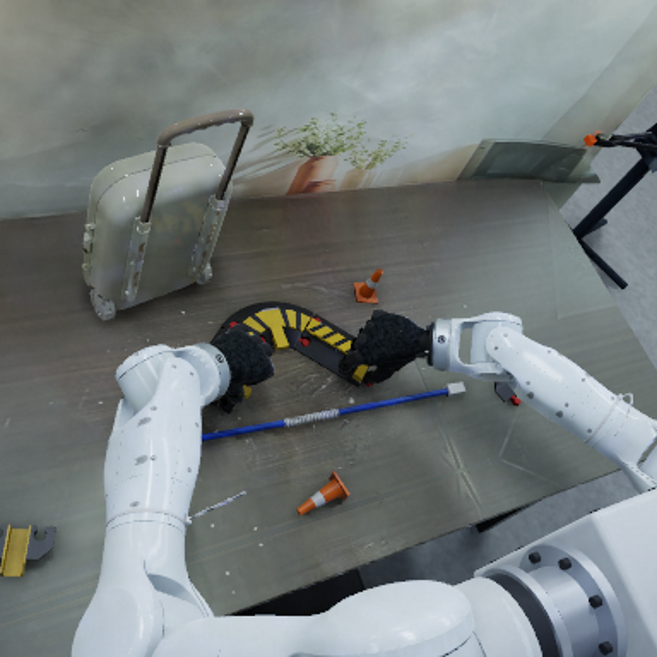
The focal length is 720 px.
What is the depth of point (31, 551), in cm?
92.3
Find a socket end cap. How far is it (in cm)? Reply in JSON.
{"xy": [24, 548], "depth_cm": 93.8}
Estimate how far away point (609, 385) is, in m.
1.449
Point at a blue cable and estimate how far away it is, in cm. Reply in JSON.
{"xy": [315, 416], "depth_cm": 116.9}
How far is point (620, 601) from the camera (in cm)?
55.7
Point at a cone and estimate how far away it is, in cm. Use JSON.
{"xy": [363, 296], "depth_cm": 134.2}
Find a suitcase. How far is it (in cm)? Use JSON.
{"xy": [187, 202], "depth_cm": 99.7}
